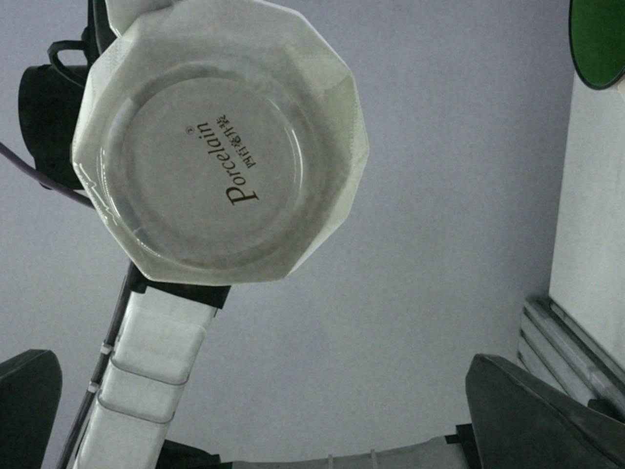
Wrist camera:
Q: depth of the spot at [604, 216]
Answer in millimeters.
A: 630
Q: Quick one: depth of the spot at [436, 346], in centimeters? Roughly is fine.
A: 86
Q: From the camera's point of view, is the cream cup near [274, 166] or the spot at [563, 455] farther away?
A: cream cup near [274, 166]
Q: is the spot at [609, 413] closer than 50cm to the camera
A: No.
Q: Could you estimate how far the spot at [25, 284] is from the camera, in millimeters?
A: 822
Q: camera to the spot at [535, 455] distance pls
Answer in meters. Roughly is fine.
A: 0.12
